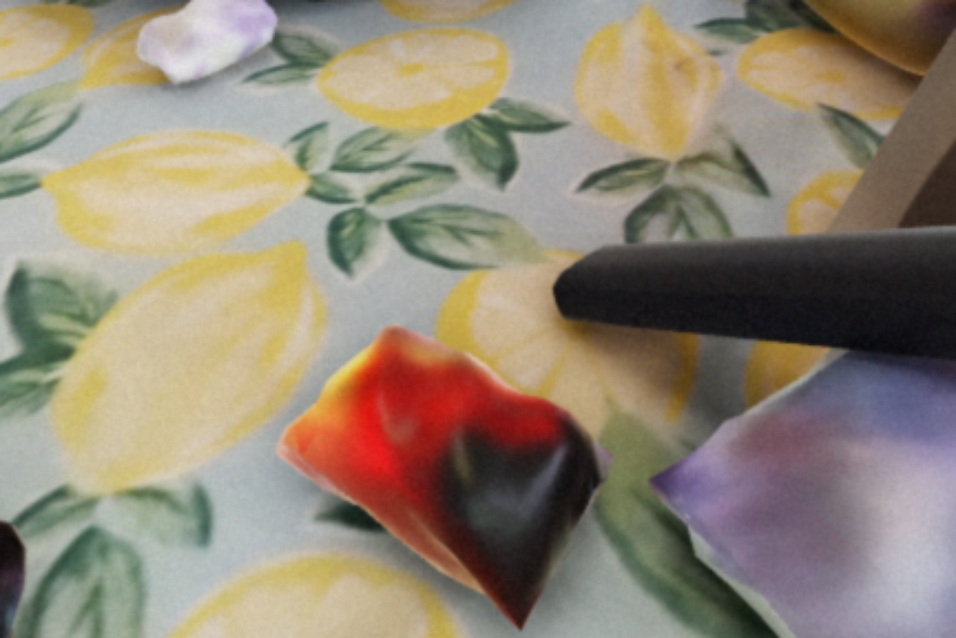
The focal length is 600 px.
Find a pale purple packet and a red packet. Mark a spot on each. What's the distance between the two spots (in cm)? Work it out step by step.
Pale purple packet: at (915, 470), depth ≈ 8.5 cm
Red packet: at (501, 526), depth ≈ 10.1 cm
Offset across the image ≈ 5.9 cm
Depth offset = 10.1 - 8.5 = 1.6 cm
Total distance = √(offset across the image² + depth offset²) = √(5.9² + 1.6²) = 6.1 cm
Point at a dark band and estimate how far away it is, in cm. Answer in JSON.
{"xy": [7, 605], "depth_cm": 9.6}
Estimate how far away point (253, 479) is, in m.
0.142
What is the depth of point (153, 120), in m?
0.235
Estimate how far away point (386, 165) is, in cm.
21.6
